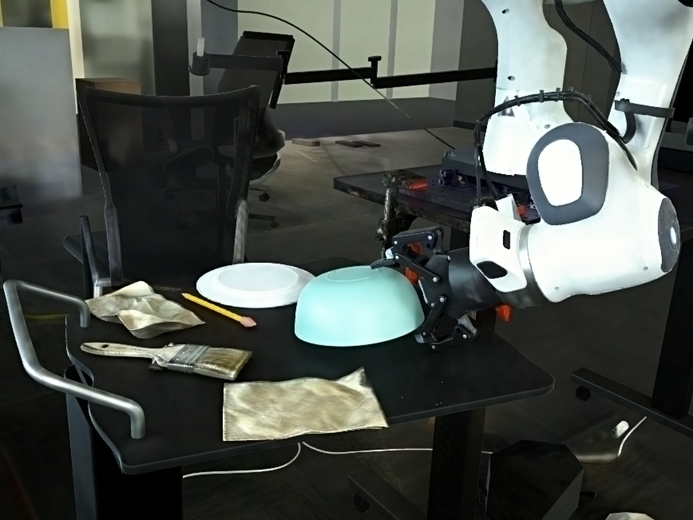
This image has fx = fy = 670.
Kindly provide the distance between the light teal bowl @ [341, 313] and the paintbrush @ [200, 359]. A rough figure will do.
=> 18 centimeters
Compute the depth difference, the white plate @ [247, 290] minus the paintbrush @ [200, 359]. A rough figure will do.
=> 22 centimeters
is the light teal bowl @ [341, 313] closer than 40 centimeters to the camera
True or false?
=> false
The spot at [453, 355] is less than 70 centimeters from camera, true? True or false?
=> false
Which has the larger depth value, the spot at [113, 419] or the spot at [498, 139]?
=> the spot at [498, 139]
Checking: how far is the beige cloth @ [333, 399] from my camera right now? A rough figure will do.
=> 74 centimeters
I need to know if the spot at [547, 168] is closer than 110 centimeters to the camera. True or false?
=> true
